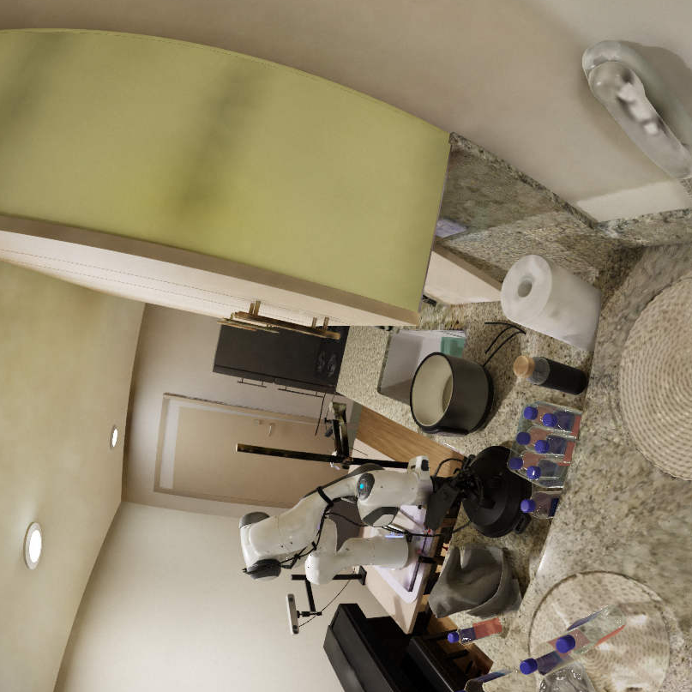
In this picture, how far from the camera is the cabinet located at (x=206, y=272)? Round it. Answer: Roughly 46 cm.
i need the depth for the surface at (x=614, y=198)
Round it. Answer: That's 56 cm.
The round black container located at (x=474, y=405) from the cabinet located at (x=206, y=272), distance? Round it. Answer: Just about 93 cm.
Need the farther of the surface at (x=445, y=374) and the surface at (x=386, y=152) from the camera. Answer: I'd go with the surface at (x=445, y=374).
